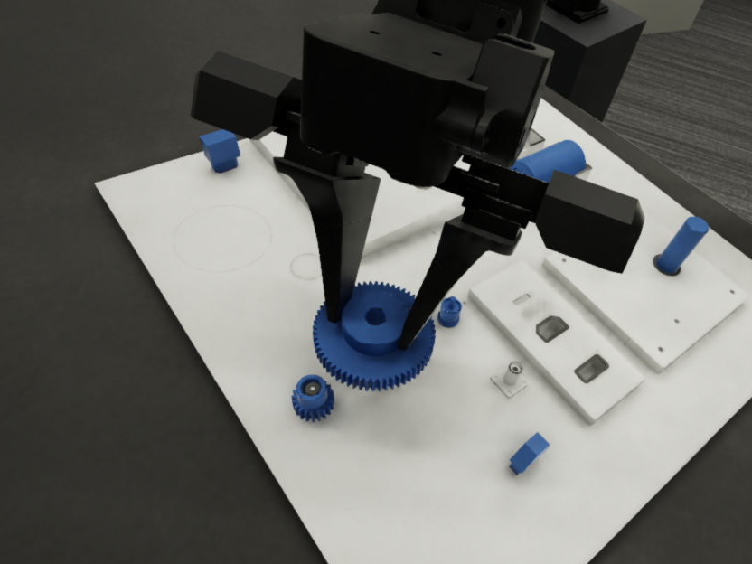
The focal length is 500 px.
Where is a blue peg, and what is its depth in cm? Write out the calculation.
Location: (672, 258)
Endpoints: (661, 270), (702, 219)
Size in pixels = √((702 − 661)² + (270 − 219)²) = 65 px
True size ≈ 4.4 cm
Distance = focal length × true size / size in pixels = 500 × 4.4 / 65 = 33.8 cm
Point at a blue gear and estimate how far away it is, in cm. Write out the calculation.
Location: (325, 399)
Endpoints: (307, 375), (318, 421)
Size in pixels = √((318 − 307)² + (421 − 375)²) = 47 px
True size ≈ 2.6 cm
Distance = focal length × true size / size in pixels = 500 × 2.6 / 47 = 27.7 cm
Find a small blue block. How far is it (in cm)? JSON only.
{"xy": [517, 463], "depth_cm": 26.6}
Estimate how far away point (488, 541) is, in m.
0.255
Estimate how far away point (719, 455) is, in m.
0.309
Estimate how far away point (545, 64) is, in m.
0.136
